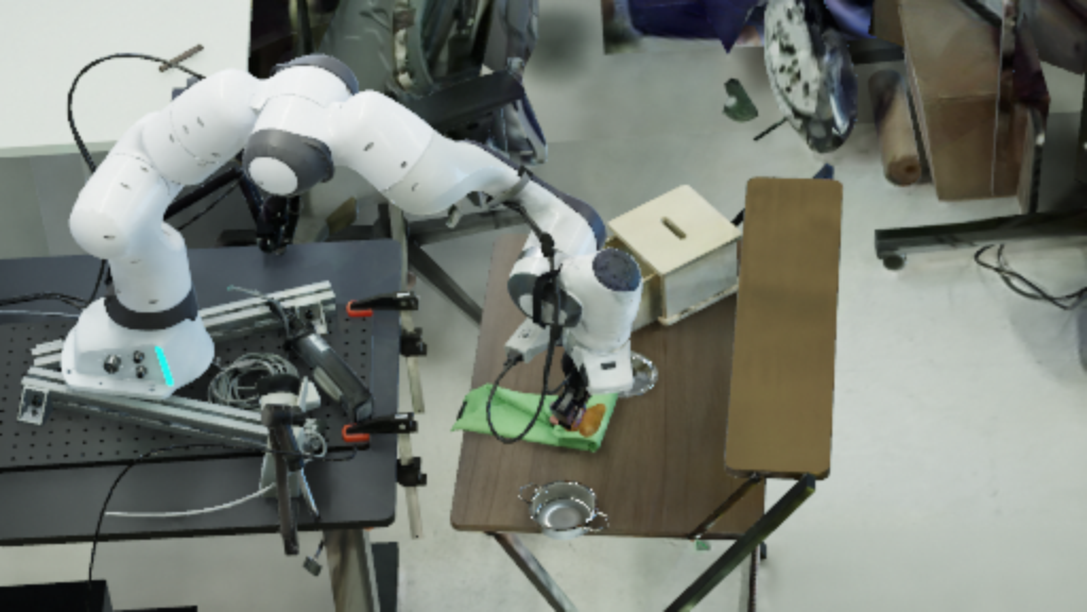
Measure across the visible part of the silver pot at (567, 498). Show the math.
Physical size ≈ 9.8 cm
Edge pixels: (531, 516), (598, 503)
Size in the image = √((598 - 531)² + (516 - 503)²) = 68 px
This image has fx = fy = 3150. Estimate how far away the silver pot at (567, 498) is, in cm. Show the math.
Depth = focal length · physical size / size in the image = 3150 · 9.8 / 68 = 454.0 cm
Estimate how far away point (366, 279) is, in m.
4.838
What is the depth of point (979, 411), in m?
5.633
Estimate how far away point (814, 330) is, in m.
4.576
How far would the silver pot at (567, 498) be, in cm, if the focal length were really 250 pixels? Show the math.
Depth = focal length · physical size / size in the image = 250 · 9.8 / 68 = 36.0 cm
